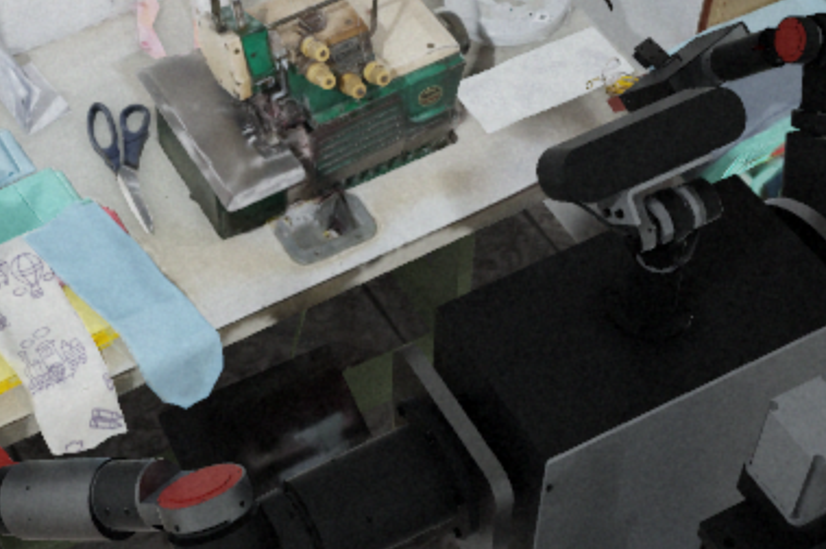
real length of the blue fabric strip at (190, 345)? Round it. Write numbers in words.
one foot
